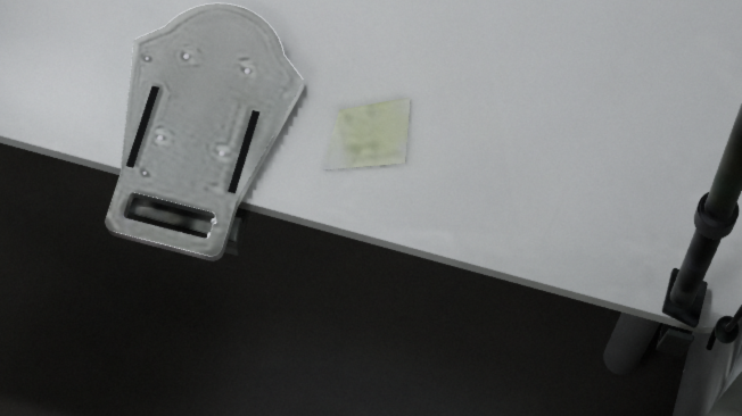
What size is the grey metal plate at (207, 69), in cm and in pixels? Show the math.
Actual size ≈ 28.6 cm
Edges: (170, 250), (234, 4)
Apparent size = √((234 - 170)² + (250 - 4)²) = 254 px
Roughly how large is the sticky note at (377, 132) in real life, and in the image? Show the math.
Actual size ≈ 8.2 cm
Edges: (331, 136), (407, 130)
Apparent size = √((407 - 331)² + (136 - 130)²) = 76 px
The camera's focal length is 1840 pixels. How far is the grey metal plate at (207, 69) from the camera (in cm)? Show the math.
Depth = focal length · actual size / apparent size = 1840 · 28.6 / 254 = 207.2 cm
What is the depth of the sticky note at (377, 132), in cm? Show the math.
Depth = focal length · actual size / apparent size = 1840 · 8.2 / 76 = 198.5 cm
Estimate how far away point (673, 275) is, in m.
1.903
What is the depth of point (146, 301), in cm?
256.9
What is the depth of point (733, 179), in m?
1.507
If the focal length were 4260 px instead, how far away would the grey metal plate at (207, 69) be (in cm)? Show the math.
Depth = focal length · actual size / apparent size = 4260 · 28.6 / 254 = 479.7 cm
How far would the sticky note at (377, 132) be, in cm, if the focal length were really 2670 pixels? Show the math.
Depth = focal length · actual size / apparent size = 2670 · 8.2 / 76 = 288.1 cm
